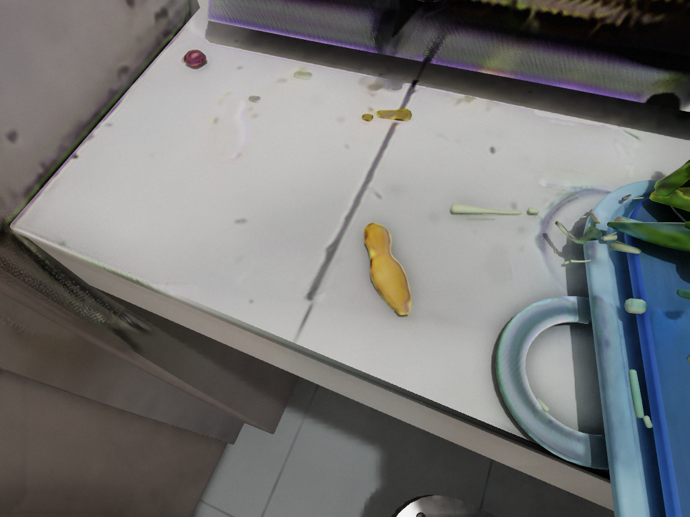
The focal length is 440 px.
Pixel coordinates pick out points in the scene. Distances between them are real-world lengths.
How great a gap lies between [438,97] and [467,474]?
2.734 feet

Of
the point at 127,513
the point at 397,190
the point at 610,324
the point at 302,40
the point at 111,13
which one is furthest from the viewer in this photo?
the point at 127,513

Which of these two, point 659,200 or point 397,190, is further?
point 397,190

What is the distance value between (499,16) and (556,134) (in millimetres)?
72

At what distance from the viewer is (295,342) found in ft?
0.664

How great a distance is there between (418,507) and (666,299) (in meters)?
0.467

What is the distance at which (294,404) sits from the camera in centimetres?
96.5

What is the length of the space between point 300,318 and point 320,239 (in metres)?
0.043

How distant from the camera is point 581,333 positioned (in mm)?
197

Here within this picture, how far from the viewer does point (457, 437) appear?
23.2 cm

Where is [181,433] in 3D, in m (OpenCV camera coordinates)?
(-0.263, 0.282, 0.710)

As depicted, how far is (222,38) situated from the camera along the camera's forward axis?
1.007 ft

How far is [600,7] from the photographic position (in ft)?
0.677

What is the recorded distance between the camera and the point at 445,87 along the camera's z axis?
27.2 centimetres

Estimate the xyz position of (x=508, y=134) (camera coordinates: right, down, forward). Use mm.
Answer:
(94, -71, 252)

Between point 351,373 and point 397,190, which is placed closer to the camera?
point 351,373

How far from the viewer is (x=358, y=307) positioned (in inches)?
8.21
